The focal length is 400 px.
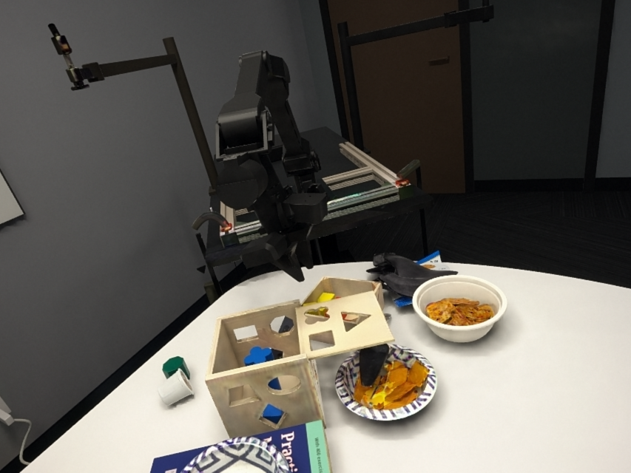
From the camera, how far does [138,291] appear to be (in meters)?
1.960

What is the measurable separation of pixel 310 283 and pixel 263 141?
45.2cm

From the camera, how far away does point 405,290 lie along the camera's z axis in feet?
2.536

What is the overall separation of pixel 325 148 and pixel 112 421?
1.259m

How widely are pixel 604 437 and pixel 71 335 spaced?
185.0cm

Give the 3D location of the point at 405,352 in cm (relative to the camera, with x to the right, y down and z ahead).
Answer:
(14.4, 18.7, 64.4)

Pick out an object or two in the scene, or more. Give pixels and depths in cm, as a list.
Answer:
- shape sorter wooden cube [227,375]: 52.2 cm
- small white cup [171,388]: 67.1 cm

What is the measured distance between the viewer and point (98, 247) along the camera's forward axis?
1.768 metres

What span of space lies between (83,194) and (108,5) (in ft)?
2.786

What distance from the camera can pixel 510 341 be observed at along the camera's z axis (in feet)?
2.193

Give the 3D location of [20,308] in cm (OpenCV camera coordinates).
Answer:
(-113.9, 27.8, 151.6)

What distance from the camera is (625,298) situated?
70.4cm

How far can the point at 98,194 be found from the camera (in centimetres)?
175.5

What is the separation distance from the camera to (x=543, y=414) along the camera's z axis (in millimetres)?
542

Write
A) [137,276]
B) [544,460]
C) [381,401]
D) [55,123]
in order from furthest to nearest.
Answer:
[137,276]
[55,123]
[381,401]
[544,460]

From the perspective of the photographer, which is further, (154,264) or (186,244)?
(186,244)

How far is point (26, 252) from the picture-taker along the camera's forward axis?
1.523 m

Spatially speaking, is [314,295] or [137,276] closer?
[314,295]
